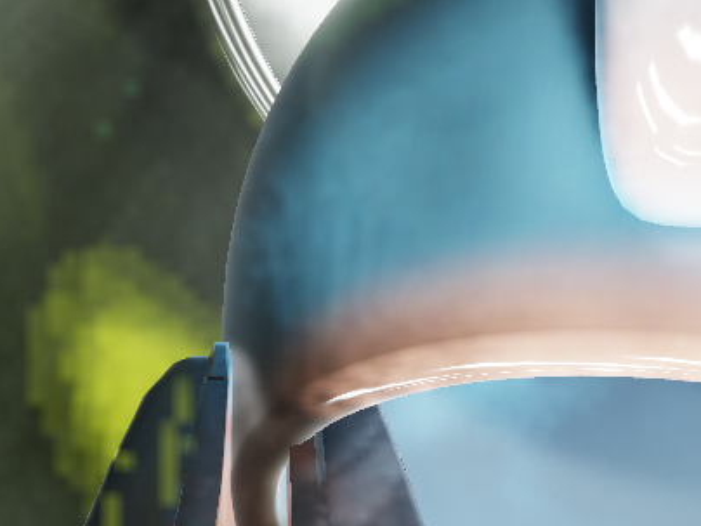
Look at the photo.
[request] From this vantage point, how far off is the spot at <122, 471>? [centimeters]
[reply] The spot at <122, 471> sits about 7.3 centimeters away.
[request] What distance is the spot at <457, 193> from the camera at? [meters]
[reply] It's 0.064 meters away.
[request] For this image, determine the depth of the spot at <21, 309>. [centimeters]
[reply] 17.2 centimeters or so.
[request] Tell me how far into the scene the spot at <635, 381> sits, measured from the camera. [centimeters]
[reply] 13.9 centimeters, roughly.
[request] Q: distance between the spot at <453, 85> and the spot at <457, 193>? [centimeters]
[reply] About 0.7 centimeters, straight-line.
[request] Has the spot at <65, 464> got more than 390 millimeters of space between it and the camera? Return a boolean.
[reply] False
